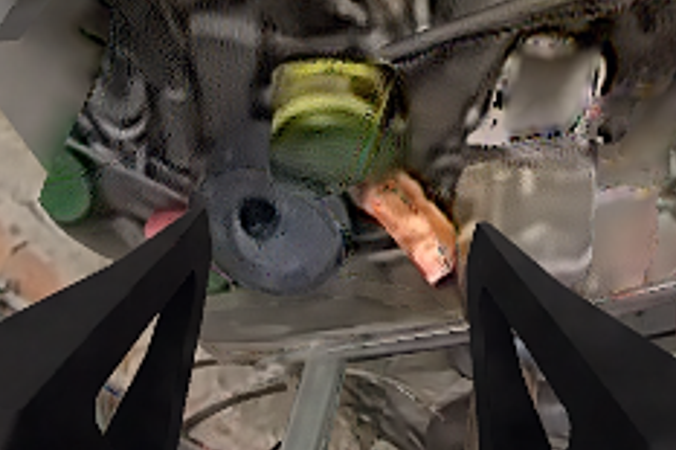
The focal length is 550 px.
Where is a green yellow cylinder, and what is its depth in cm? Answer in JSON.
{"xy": [323, 140], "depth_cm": 17.2}
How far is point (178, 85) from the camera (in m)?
0.228
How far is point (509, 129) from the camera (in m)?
0.201
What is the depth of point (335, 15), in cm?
19.7
